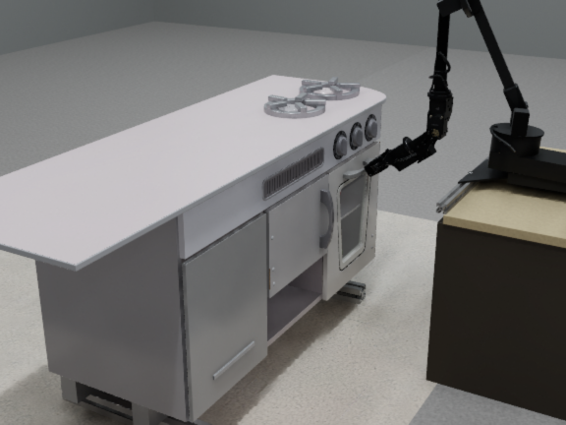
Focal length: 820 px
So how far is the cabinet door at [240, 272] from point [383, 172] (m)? ~1.53m
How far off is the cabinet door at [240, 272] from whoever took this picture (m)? ~1.43m
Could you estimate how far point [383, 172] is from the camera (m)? ~2.88m
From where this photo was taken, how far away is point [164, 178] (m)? ~1.35m
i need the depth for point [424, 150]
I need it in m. ~1.67m
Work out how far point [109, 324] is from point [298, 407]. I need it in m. ~0.42m
